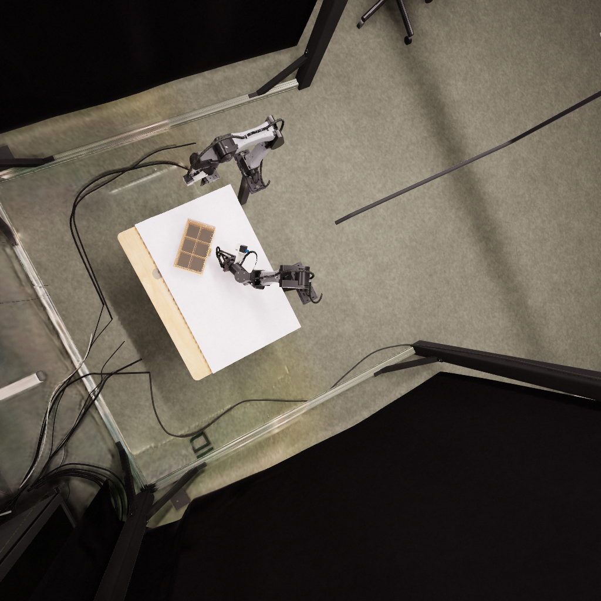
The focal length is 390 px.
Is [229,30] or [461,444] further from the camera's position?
[229,30]

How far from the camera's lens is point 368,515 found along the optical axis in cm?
152.8

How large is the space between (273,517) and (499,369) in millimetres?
1306

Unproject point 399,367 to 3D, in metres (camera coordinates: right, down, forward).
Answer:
(0.667, 0.449, 2.641)

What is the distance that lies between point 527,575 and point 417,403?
1362mm

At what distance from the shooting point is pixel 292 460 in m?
2.41

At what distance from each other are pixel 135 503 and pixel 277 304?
135.3cm

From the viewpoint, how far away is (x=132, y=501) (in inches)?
84.47

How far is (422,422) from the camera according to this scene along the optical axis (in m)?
2.08

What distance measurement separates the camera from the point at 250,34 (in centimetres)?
221.3

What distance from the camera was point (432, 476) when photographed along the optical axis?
1.62m

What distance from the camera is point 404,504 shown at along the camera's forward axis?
1520 millimetres

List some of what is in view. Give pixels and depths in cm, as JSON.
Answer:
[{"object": "translucent brown storage box", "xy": [192, 263], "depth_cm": 181.4}]

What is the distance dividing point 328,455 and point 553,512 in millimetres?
1252

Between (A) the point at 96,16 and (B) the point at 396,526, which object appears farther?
(A) the point at 96,16

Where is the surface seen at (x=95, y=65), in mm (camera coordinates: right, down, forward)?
(-990, -1138, 1894)

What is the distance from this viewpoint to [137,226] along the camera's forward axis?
1.86 metres

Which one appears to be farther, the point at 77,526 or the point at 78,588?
the point at 77,526
